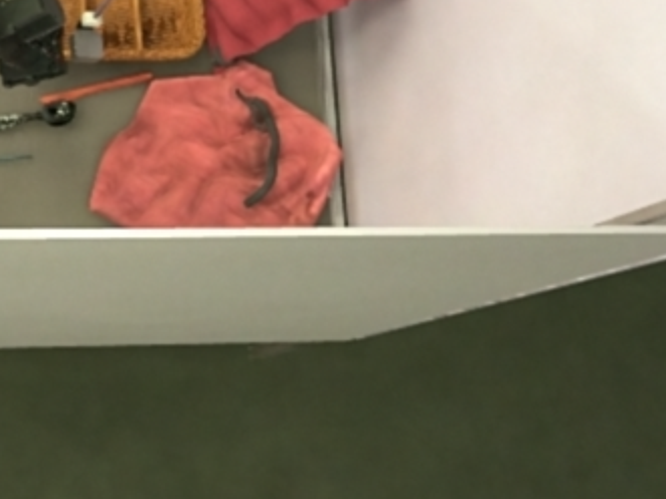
**Question:** I want to know how far the red crumpled cloth at [200, 147] is from the spot at pixel [300, 214]. (in feet)
**Answer:** 0.6 feet.

**Question:** Please give distance of the spot at pixel [632, 5] from the spot at pixel [280, 15]. (in feet)
**Answer:** 2.3 feet.

**Question:** Order the red crumpled cloth at [200, 147] and the spot at pixel [598, 208] by distance to the camera: which is closest?
**Answer:** The spot at pixel [598, 208].

**Question:** Based on this photo, what's the distance between the spot at pixel [572, 39] and the spot at pixel [17, 244] (feet)?
**Answer:** 2.0 feet.

**Question:** How far away does the spot at pixel [17, 244] sit from the point where this was shot (feet)?
**Answer:** 2.1 feet.

**Question:** What's the depth to the spot at pixel [280, 15] (feet)?
**Answer:** 4.9 feet.

**Question:** am i right that the spot at pixel [145, 113] is further from camera than the spot at pixel [632, 5]
**Answer:** Yep.

**Question:** what is distance between the spot at pixel [598, 208] and the spot at pixel [145, 113]
(in feet)
**Answer:** 2.7 feet.

